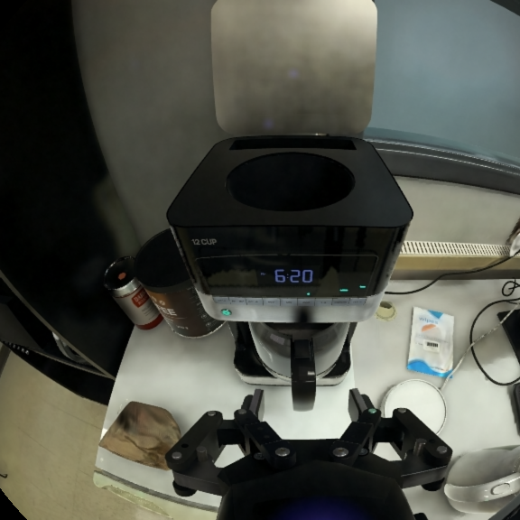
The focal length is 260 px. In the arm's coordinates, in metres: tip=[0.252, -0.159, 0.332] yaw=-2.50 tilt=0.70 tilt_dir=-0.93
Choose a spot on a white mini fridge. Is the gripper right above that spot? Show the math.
White mini fridge: at (138, 492)
Going straight down, the gripper lands at: (301, 432)
Gap right in the image ≈ -0.281 m
Gap up in the image ≈ -0.161 m
Image right, in the arm's axes = (cos(yaw), sin(yaw)) = (cos(-2.50), sin(-2.50)) = (-0.801, -0.598)
Image up, in the arm's axes = (-sin(yaw), cos(yaw)) = (0.598, -0.801)
Move = gap right * image right + gap up * image up = -0.281 * (-0.801, -0.598) + (-0.161) * (0.598, -0.801) = (0.129, 0.297) m
New position = tip + move = (0.252, -0.159) + (0.129, 0.297) = (0.381, 0.138) m
Length of the move = sqrt(0.129^2 + 0.297^2) = 0.324 m
Lined up (within 0.02 m)? 0.324 >= 0.02, so no
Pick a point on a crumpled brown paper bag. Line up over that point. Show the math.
Crumpled brown paper bag: at (158, 431)
Going straight down, the gripper lands at: (301, 432)
Gap right in the image ≈ -0.224 m
Gap up in the image ≈ -0.035 m
Image right, in the arm's axes = (cos(yaw), sin(yaw)) = (cos(-2.50), sin(-2.50)) = (-0.801, -0.598)
Image up, in the arm's axes = (-sin(yaw), cos(yaw)) = (0.598, -0.801)
Move = gap right * image right + gap up * image up = -0.224 * (-0.801, -0.598) + (-0.035) * (0.598, -0.801) = (0.158, 0.162) m
New position = tip + move = (0.252, -0.159) + (0.158, 0.162) = (0.410, 0.003) m
Length of the move = sqrt(0.158^2 + 0.162^2) = 0.226 m
Lined up already (within 0.02 m)? 0.226 >= 0.02, so no
